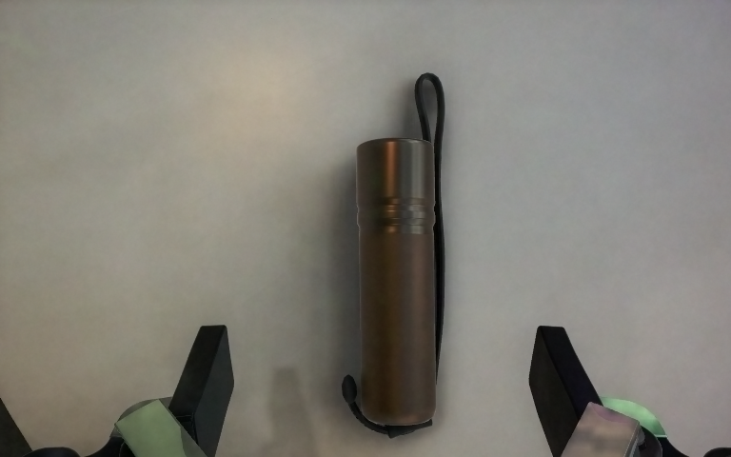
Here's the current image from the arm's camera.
depth to the point at (21, 151) (m) = 0.22
the point at (680, 260) → the point at (70, 356) length (m) = 0.22
depth of the flashlight at (392, 299) (m) = 0.18
camera distance the point at (680, 260) minus the point at (207, 445) (m) = 0.07
distance the flashlight at (392, 299) to the point at (207, 445) (m) = 0.07
camera range to the point at (294, 190) (m) = 0.21
the point at (44, 288) z distance from camera (m) = 0.21
camera depth of the point at (518, 307) (m) = 0.21
